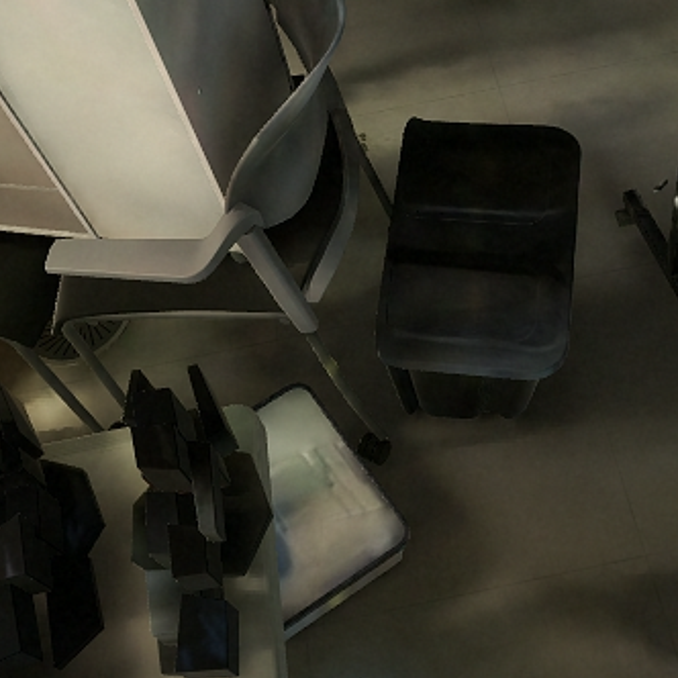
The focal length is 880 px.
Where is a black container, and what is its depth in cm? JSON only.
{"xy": [458, 293], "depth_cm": 150.4}
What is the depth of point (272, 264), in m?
1.211
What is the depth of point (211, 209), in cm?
124.1
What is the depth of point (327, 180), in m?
1.441
